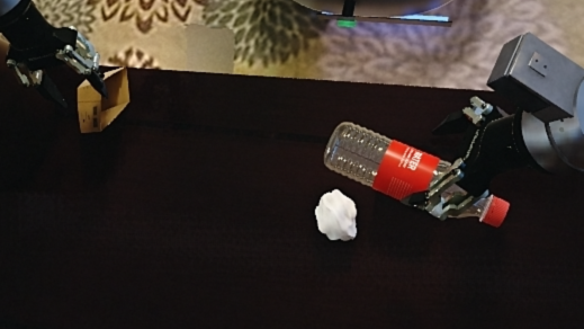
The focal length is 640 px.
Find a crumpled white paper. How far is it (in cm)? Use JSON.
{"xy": [335, 223], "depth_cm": 74.4}
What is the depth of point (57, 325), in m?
0.881
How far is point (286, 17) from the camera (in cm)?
169.4
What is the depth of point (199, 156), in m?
0.849
